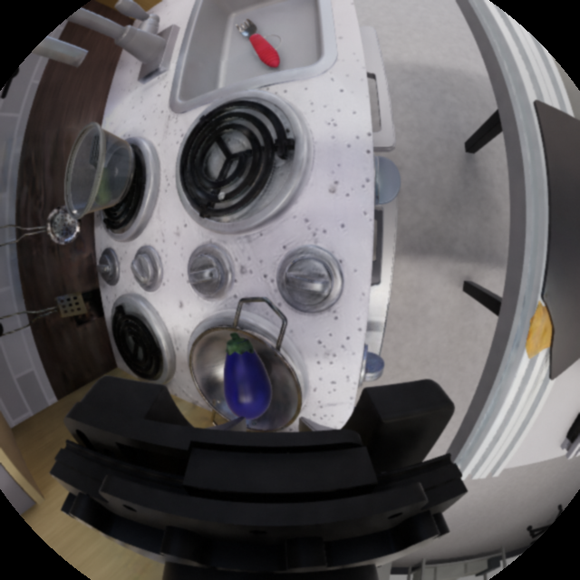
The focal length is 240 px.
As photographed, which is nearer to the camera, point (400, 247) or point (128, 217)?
point (128, 217)

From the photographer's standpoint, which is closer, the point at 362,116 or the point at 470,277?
the point at 362,116

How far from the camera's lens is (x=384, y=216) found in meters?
0.276

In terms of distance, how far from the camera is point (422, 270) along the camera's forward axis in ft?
2.266

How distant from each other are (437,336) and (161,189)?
85.4 cm

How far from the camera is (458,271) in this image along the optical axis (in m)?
0.649

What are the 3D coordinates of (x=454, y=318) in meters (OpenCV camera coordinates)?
(0.554, 0.096, 0.683)

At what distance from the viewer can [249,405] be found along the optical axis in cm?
16.2

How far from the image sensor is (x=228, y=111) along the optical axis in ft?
0.542

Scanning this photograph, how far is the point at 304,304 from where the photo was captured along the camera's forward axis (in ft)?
0.602

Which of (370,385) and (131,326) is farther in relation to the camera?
(370,385)

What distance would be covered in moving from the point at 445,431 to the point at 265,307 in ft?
3.502

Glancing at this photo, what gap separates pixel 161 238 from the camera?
23.2 centimetres

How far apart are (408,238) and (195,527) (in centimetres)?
79.2

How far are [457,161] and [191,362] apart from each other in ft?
2.833

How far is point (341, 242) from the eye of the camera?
0.574 feet

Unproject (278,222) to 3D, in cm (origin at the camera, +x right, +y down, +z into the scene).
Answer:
(-0.9, -5.4, 18.7)
